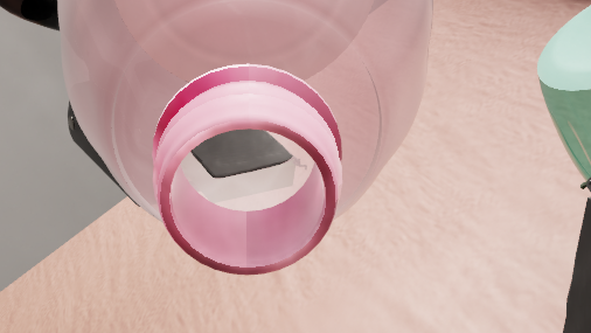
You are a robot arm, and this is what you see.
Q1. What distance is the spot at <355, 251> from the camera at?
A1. 624 mm

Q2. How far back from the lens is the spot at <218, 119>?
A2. 124 mm

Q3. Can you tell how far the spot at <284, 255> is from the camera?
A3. 134 mm

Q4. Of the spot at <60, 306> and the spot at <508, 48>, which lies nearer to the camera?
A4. the spot at <508, 48>

